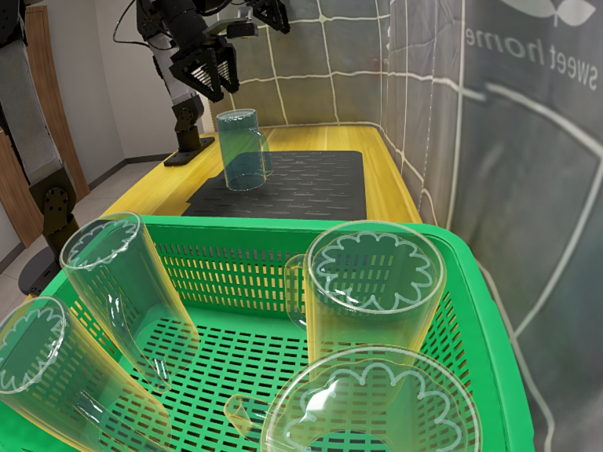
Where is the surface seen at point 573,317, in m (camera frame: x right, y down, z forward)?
(0.160, 0.054, 0.107)

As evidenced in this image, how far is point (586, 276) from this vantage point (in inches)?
4.01

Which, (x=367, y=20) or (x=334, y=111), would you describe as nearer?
(x=367, y=20)

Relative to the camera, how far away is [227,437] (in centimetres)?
17.1

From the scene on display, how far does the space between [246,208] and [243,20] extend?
0.962ft

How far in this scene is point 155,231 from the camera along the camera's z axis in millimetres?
255

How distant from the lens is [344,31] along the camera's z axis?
0.661 metres

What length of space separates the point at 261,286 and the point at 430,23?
42.1 centimetres

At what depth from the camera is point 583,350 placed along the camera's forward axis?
0.307 feet

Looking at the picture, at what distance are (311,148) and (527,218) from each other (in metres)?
0.567

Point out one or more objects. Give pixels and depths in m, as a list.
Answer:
- clear beer glass (380, 299): 0.115 m
- green plastic basket (221, 231): 0.242 m

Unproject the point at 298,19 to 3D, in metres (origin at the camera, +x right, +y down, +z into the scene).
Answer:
(-0.007, -0.560, 0.632)

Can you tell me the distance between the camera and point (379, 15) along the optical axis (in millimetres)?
613

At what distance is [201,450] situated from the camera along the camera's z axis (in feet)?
0.525

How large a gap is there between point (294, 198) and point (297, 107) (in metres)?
0.481

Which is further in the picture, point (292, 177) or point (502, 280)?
point (292, 177)

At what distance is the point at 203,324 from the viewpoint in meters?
0.265

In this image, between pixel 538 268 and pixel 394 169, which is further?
pixel 394 169
